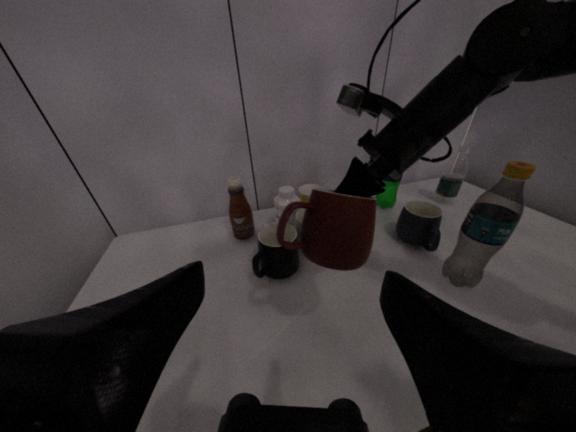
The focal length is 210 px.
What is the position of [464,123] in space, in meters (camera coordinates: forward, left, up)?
(0.749, -0.637, 0.333)

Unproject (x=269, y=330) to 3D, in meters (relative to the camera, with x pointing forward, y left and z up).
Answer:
(0.363, 0.029, -0.193)

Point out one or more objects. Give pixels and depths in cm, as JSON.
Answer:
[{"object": "red mug", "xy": [350, 238], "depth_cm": 23.0}, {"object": "brown coffee bottle", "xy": [240, 222], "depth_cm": 53.4}, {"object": "clear water bottle", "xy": [458, 171], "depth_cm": 61.0}, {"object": "soda bottle", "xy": [502, 206], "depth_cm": 31.1}, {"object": "dark blue mug", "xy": [414, 223], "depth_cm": 48.2}]

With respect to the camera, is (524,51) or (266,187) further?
(266,187)

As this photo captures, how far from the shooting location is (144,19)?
1.376ft

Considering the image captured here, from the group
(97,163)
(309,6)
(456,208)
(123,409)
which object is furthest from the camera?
(456,208)

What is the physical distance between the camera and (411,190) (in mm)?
761

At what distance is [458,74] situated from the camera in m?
0.203

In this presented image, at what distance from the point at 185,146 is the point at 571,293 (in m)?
0.870

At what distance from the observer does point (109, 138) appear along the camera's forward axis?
50.1 centimetres

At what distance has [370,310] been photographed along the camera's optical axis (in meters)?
0.383

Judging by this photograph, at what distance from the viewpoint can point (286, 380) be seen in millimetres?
302

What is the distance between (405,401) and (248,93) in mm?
646

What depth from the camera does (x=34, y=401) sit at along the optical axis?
0.052 m

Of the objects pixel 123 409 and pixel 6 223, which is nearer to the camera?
pixel 123 409

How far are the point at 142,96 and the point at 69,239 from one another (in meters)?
0.353

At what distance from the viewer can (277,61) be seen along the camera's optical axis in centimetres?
50.9

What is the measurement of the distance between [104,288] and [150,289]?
512mm
